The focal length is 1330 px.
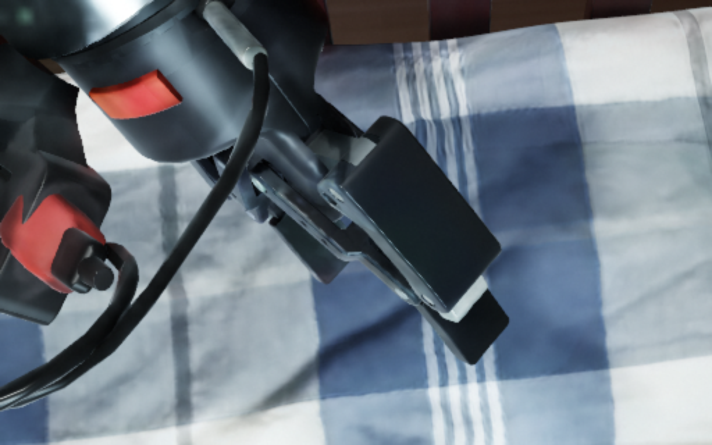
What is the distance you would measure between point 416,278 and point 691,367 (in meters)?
0.367

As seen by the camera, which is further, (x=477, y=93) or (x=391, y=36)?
(x=391, y=36)

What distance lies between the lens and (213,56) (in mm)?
376

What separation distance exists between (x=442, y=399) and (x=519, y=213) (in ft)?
0.363

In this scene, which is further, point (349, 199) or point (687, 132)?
point (687, 132)

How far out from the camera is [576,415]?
2.361ft

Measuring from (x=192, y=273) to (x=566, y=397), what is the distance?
0.722ft

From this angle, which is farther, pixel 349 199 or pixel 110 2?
pixel 349 199

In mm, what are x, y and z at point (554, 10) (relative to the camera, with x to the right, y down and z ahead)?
(233, -250, 1561)

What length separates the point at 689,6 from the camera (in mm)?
1555

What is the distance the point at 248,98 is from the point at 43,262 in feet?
0.321

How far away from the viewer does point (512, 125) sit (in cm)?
75.3

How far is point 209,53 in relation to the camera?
376mm

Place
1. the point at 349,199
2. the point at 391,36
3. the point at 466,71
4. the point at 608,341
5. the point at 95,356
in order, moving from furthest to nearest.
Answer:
1. the point at 391,36
2. the point at 466,71
3. the point at 608,341
4. the point at 349,199
5. the point at 95,356

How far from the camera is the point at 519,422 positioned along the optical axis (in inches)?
28.35

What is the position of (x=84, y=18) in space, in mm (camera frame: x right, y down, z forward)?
(-73, -54, 355)

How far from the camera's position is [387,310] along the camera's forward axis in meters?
0.737

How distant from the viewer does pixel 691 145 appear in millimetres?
754

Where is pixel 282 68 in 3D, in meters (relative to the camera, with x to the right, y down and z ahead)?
(-0.021, -0.045, 0.389)

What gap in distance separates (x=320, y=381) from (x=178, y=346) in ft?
0.278

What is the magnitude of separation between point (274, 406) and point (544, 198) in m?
0.189

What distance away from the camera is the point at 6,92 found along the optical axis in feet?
1.212

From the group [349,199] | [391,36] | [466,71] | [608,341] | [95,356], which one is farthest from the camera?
[391,36]
